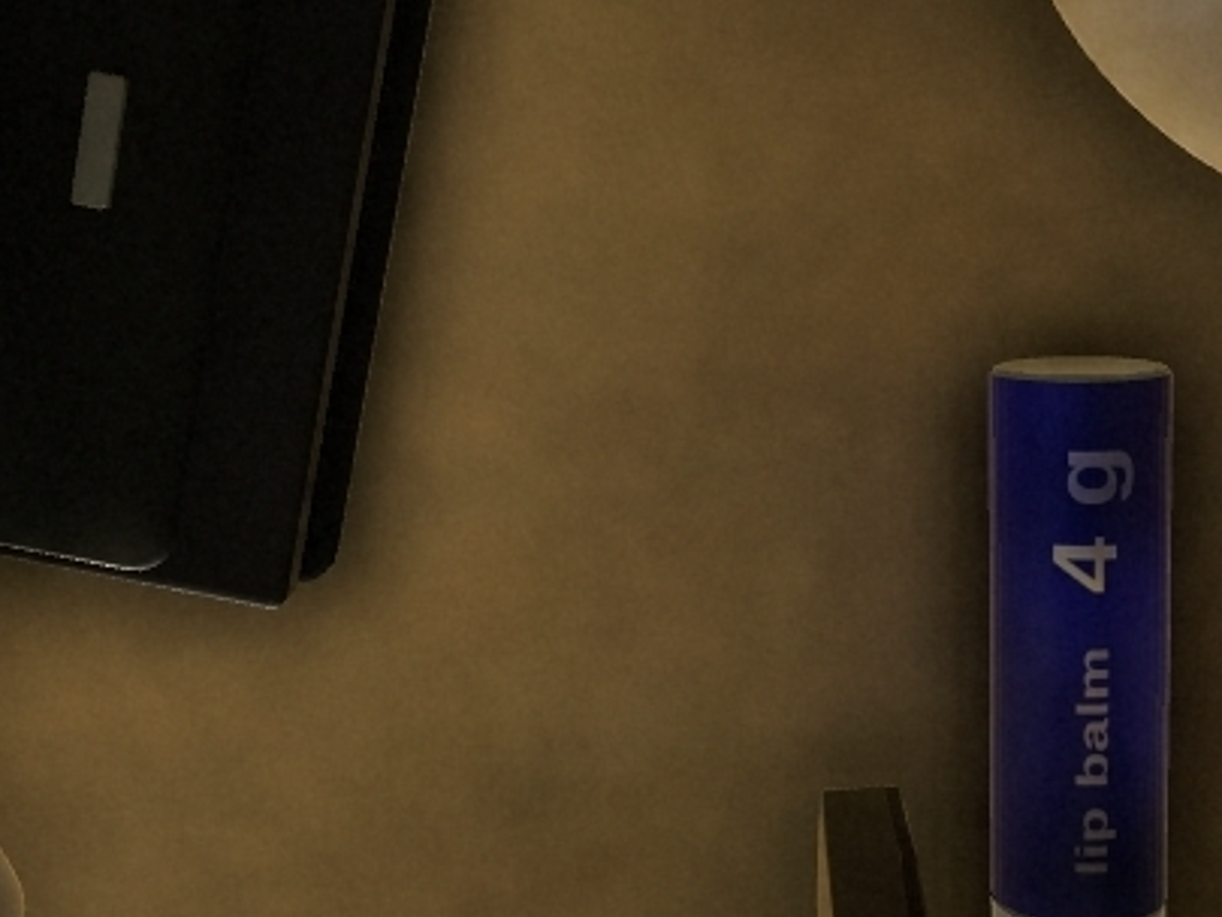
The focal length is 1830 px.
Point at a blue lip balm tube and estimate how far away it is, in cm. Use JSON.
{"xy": [1057, 746], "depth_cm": 17.0}
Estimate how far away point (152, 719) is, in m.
0.188
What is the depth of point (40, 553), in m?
0.175
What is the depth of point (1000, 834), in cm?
17.6
